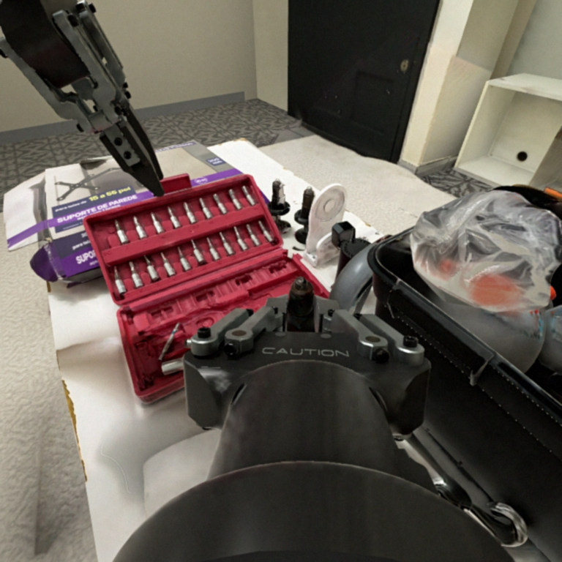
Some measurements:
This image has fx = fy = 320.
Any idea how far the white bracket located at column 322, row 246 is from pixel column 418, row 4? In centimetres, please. Roughly 165.9 cm in a straight line.
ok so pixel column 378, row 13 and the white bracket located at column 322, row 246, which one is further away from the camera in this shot Pixel column 378, row 13, it's more distant.
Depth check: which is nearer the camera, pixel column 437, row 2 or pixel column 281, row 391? Pixel column 281, row 391, I think.
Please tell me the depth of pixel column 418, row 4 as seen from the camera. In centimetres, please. It's 143.6 cm away.
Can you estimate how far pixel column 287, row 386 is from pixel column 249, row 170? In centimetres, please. It comes to 65.5 cm.
